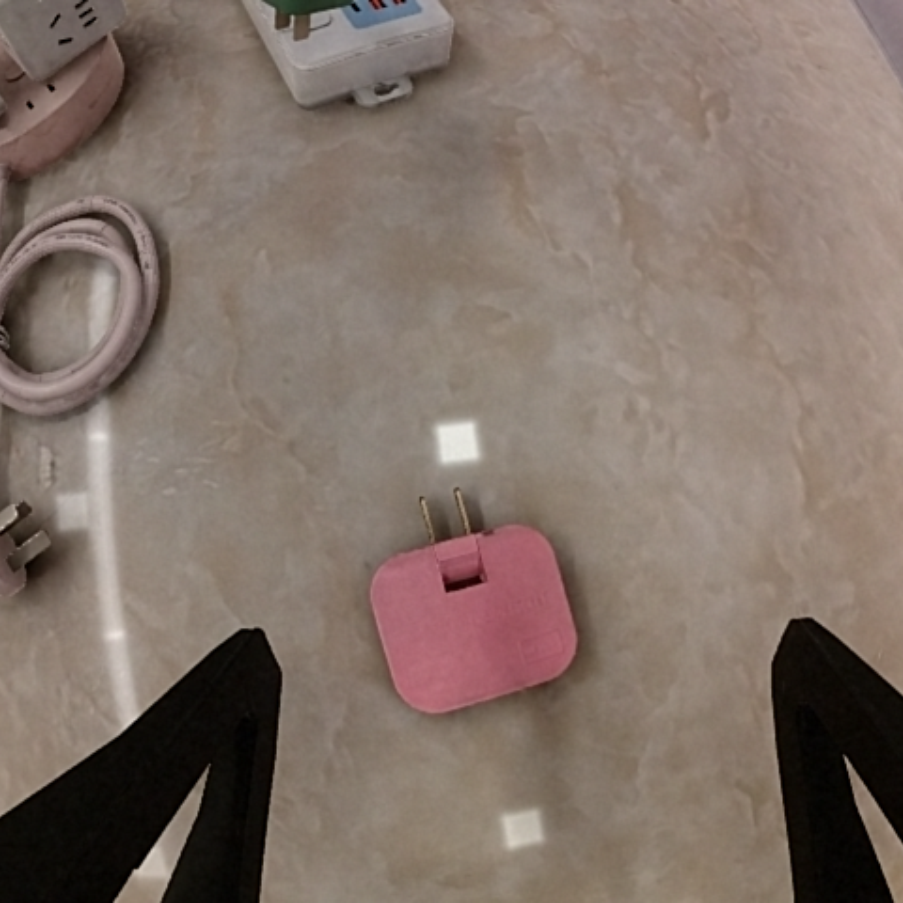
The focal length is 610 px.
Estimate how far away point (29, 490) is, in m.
0.194
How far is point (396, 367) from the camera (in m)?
0.228
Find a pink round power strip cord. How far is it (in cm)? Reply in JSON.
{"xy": [0, 570], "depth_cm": 16.3}
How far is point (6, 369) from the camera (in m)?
0.182
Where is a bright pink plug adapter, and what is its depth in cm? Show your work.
Location: (510, 633)
Edge pixels: (376, 620), (558, 568)
Size in pixels = √((558 - 376)² + (620 - 568)²) = 189 px
Real size ≈ 6.4 cm
Distance from the camera = focal length · real size / size in pixels = 610 · 6.4 / 189 = 20.7 cm
